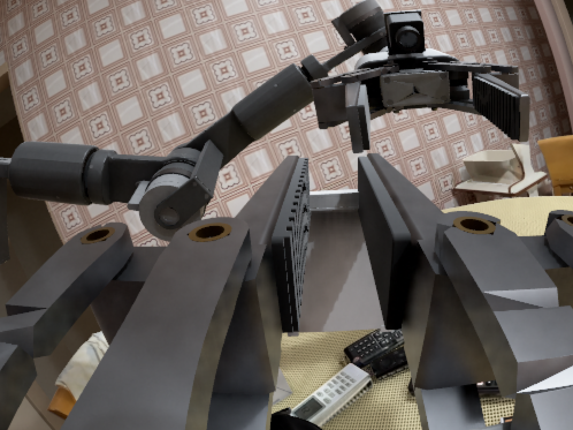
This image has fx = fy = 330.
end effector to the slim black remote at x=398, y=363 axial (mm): 212
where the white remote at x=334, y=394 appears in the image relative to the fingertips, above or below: below
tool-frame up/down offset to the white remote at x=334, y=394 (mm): down by 343
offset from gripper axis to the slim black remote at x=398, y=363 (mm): right by 101, down by 316
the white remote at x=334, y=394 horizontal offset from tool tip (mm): right by 10
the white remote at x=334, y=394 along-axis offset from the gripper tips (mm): 180
